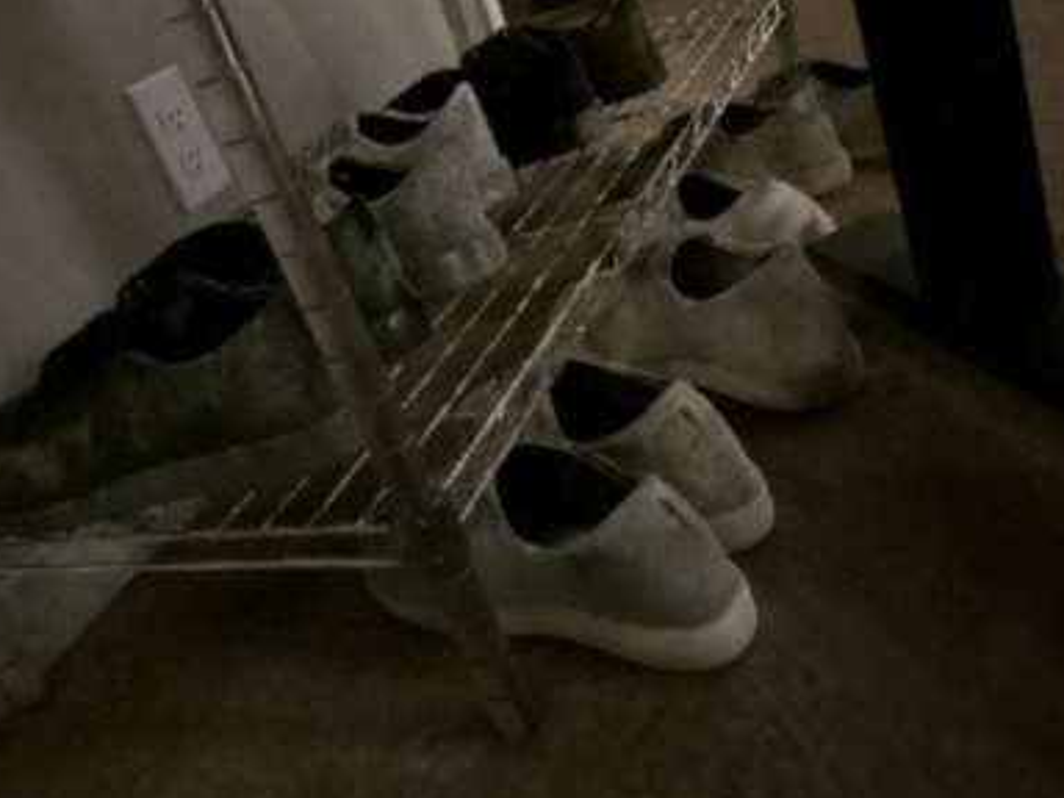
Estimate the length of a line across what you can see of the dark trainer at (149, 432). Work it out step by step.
Physical size ≈ 11.6 cm
Edges: (120, 302), (165, 504)
Size in pixels = √((165 - 120)² + (504 - 302)²) = 207 px
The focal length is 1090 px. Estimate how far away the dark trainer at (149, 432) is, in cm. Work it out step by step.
Depth = focal length · physical size / size in pixels = 1090 · 11.6 / 207 = 61.1 cm
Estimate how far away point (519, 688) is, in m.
0.55
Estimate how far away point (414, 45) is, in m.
1.37
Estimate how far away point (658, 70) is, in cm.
100.9
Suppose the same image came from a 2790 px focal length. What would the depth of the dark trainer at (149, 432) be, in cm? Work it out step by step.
Depth = focal length · physical size / size in pixels = 2790 · 11.6 / 207 = 156.3 cm
